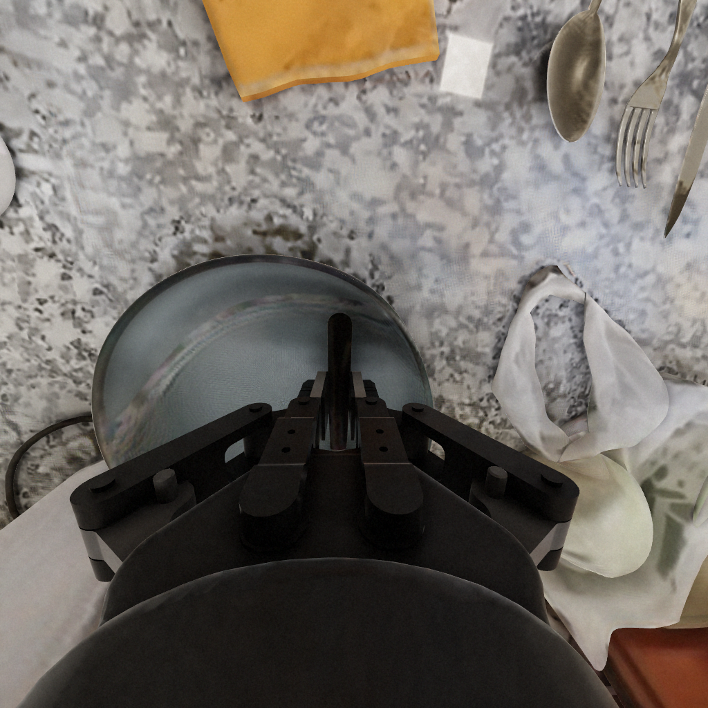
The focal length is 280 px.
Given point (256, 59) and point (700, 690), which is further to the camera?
point (700, 690)

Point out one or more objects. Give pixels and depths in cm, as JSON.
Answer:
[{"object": "dark wire roll holder", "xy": [14, 461], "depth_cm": 19.0}, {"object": "table knife", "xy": [702, 135], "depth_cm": 16.9}, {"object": "fork", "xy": [657, 89], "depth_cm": 16.0}, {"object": "metal spoon", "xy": [587, 80], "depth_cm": 15.7}, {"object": "white plastic bag", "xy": [663, 469], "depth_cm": 20.2}]

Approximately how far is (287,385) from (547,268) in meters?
0.192

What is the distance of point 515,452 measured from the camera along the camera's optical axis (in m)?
0.085

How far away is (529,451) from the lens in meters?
0.226

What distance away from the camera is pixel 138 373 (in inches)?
6.27

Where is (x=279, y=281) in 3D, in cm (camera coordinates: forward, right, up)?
(15.9, -4.3, 4.2)

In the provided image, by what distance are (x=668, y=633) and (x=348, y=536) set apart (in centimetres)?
38.1

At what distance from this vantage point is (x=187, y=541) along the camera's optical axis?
0.056m

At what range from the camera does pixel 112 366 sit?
0.142m

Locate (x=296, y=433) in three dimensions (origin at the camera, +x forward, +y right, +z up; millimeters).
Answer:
(84, -17, -24)

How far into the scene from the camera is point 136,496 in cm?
7.0

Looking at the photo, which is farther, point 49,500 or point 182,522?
point 49,500

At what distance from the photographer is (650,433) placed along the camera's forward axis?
202 millimetres

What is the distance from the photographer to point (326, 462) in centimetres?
8.1

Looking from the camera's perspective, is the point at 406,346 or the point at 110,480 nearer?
the point at 110,480

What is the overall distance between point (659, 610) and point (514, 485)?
0.259 metres

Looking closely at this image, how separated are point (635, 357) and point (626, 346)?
11 millimetres
